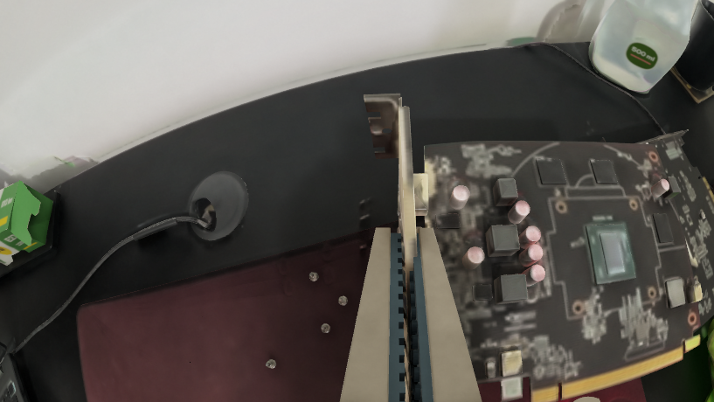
Q1. Ignoring left-right and up-down, how far ahead of the fingers along the gripper's axis is the green white carton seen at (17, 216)?
(1) 0.067 metres
(2) 0.147 metres
A1. (1) 0.067 metres

Q2. how far is the dark cable seen at (140, 235) off the gripper centerline, left or right?
(1) left 0.206 metres
(2) right 0.206 metres
A2. (1) left 0.206 metres

Q3. In the left-right direction, how far is the green white carton from the fingers?
(1) right 0.370 metres
(2) left 0.370 metres
A3. (2) left 0.370 metres

Q4. How far off is the black mug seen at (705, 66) from the hand's fingertips?
(1) 0.960 metres
(2) 0.211 metres
(3) 0.450 metres
A4. (3) 0.450 metres

Q5. From the tips of the fingers, how far forward along the approach axis is the dark cable seen at (140, 235)?
(1) 0.093 metres
(2) 0.055 metres
(3) 0.156 metres
A5. (1) 0.093 metres

Q6. Measure how far the spray bottle seen at (651, 48) is from the gripper's fingertips.
(1) 0.318 metres
(2) 2.268 metres
(3) 1.179 metres
(4) 0.613 metres
A6. (1) 0.318 metres

